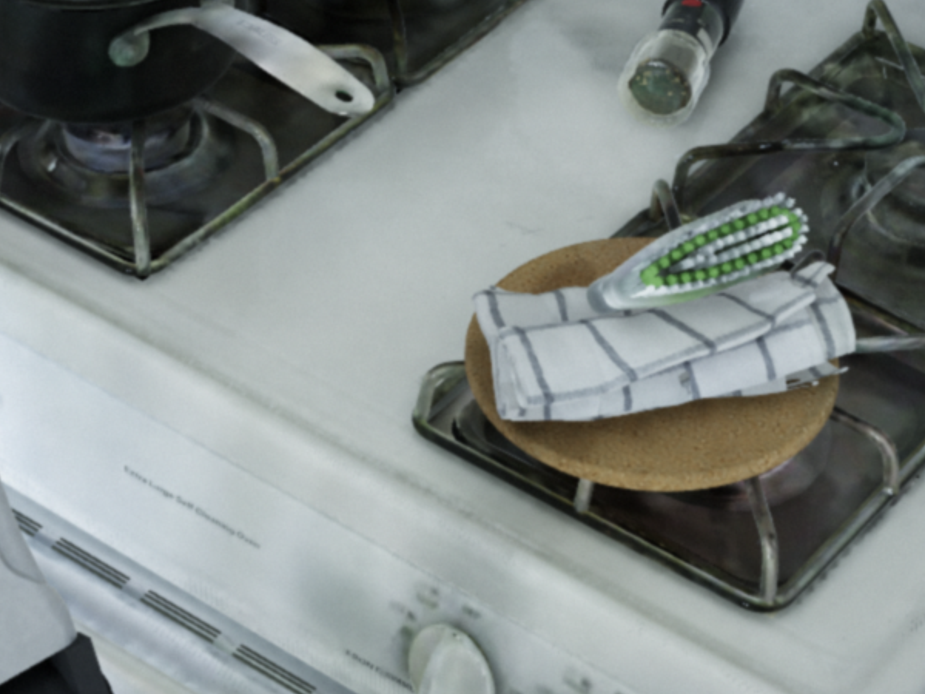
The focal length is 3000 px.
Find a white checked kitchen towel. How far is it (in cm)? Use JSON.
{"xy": [671, 361], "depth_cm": 138.5}
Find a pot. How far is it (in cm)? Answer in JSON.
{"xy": [185, 39], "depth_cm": 158.4}
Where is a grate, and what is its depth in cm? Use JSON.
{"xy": [421, 426], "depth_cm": 147.8}
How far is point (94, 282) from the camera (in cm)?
157.0
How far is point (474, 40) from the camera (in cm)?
173.5
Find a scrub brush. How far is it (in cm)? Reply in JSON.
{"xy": [689, 250], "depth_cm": 138.9}
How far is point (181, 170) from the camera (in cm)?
166.4
